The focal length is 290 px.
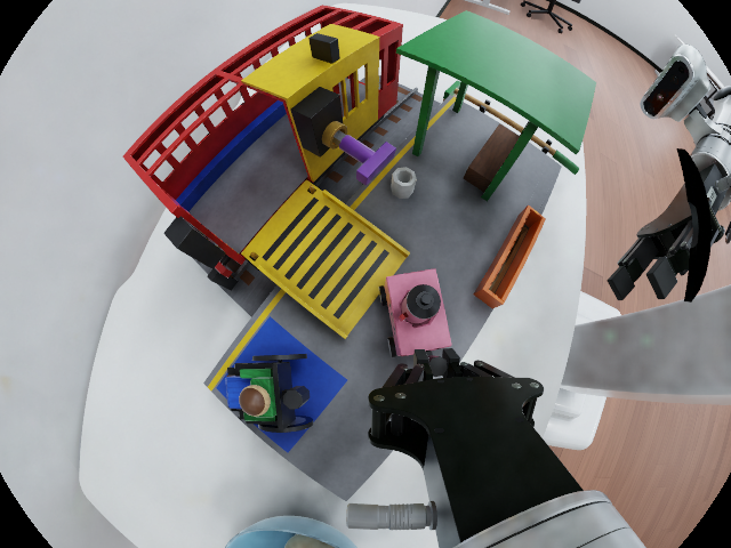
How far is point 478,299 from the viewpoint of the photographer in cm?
25.4

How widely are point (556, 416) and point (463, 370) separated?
754 millimetres

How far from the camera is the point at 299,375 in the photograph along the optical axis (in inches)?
9.43

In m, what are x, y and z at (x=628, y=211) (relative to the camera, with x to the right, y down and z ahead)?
(1.534, -0.363, 1.143)

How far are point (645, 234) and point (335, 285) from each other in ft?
0.891

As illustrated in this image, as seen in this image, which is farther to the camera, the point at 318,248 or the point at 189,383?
the point at 189,383

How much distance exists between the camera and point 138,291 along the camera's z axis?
1.011ft

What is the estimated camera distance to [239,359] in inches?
9.58

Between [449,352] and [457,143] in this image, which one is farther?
[457,143]

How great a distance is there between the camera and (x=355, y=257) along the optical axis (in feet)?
0.848

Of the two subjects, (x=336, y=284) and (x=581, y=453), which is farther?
(x=581, y=453)

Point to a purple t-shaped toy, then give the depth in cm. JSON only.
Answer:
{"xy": [359, 153], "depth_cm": 19.7}

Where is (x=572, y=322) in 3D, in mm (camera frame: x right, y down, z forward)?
(257, 60, 287)

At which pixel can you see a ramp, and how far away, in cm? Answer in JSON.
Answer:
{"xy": [314, 270], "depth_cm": 25.3}

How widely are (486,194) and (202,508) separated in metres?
0.504

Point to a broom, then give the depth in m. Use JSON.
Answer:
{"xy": [561, 156], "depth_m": 0.307}

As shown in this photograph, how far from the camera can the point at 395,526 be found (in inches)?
2.45

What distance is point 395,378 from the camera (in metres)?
0.149

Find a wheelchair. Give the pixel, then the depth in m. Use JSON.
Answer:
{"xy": [272, 403], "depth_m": 0.173}

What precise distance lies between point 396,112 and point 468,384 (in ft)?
1.218

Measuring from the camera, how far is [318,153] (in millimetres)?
211
